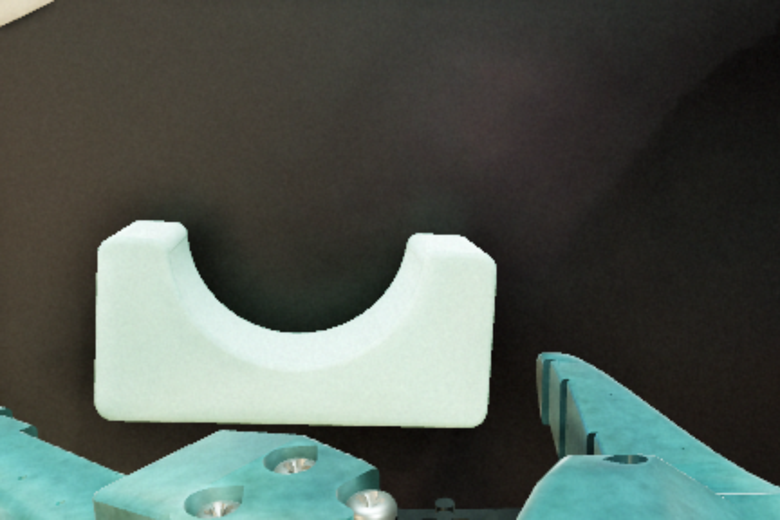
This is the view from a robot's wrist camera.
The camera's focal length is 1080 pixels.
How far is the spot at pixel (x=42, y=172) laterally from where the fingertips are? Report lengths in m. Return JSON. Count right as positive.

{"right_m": -0.073}

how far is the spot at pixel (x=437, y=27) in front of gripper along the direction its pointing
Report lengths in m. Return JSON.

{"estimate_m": 0.027}

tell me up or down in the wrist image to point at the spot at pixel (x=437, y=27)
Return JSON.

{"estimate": "up"}

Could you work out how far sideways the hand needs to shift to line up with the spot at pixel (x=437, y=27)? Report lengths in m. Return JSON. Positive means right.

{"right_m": -0.004}

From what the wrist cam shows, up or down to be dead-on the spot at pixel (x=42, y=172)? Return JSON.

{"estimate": "up"}

